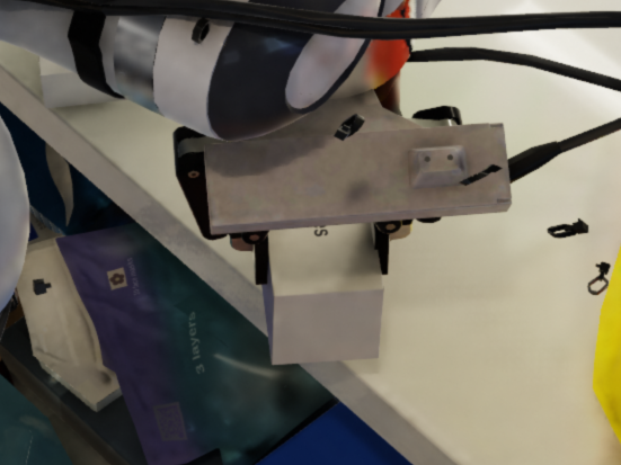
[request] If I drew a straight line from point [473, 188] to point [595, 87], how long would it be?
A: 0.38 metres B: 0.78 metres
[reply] A: 0.38 metres
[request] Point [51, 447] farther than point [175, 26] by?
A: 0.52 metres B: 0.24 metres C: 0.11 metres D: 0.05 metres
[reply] A: 0.52 metres
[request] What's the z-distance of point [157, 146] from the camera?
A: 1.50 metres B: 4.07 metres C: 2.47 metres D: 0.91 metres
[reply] A: 1.50 metres
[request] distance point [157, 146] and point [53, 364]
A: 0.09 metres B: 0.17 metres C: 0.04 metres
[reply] B: 0.17 metres
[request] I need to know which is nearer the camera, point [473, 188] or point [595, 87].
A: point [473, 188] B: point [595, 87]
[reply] A: point [473, 188]
